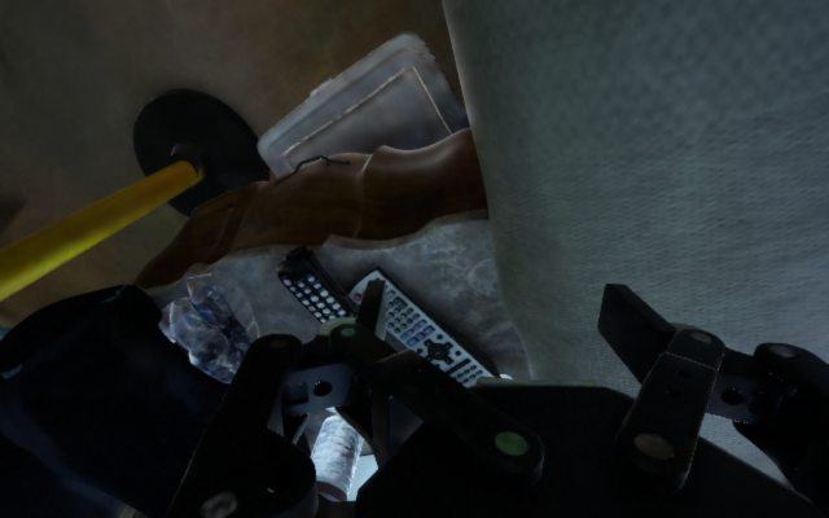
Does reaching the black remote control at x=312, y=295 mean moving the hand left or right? My answer: left.
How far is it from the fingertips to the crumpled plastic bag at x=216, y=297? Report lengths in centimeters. The crumpled plastic bag at x=216, y=297 is 33.8 centimeters away.
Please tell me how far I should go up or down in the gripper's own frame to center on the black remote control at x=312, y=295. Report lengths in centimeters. You'd move 10.4 centimeters down.
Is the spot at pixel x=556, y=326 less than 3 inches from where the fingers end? Nope
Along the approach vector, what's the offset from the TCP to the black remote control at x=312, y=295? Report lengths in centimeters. The black remote control at x=312, y=295: 20.6 centimeters.
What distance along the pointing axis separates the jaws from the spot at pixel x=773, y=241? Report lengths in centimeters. About 1.6 centimeters along the axis.
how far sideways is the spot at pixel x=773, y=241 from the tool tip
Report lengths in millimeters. Approximately 130 millimeters to the right.
